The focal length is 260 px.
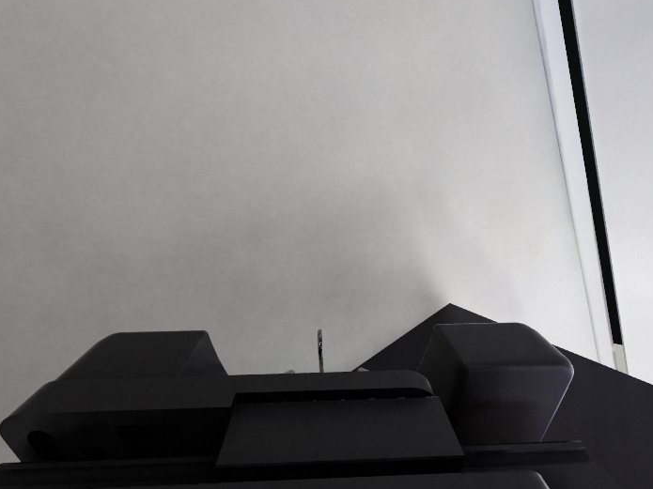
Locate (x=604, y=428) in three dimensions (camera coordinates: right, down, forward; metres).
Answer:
(0.220, 0.147, 0.193)

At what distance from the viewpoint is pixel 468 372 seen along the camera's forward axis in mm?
41

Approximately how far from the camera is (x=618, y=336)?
1.892 feet

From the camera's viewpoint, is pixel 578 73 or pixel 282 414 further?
pixel 578 73

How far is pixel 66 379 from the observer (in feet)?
0.132

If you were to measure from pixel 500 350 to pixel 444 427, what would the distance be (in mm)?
19

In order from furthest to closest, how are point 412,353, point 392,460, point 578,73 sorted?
point 578,73 → point 412,353 → point 392,460

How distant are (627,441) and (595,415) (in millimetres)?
22

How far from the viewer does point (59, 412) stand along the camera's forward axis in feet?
0.113

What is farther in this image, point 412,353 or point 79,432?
point 412,353

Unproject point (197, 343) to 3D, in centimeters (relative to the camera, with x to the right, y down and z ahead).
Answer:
(-2.3, 1.9, 4.7)

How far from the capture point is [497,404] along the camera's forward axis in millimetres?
44

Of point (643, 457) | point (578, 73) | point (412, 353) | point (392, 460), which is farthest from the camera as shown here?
point (578, 73)

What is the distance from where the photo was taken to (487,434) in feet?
0.156

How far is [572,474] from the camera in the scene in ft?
0.104

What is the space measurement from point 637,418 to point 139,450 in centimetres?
32.8

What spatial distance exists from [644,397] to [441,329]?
304mm

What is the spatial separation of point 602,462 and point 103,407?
304mm

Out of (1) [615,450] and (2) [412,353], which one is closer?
(1) [615,450]

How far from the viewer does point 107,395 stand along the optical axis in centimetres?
3.6

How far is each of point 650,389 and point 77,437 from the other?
1.180 feet

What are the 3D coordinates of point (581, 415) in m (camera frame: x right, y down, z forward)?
(0.215, 0.146, 0.207)

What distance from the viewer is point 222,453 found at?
0.031m
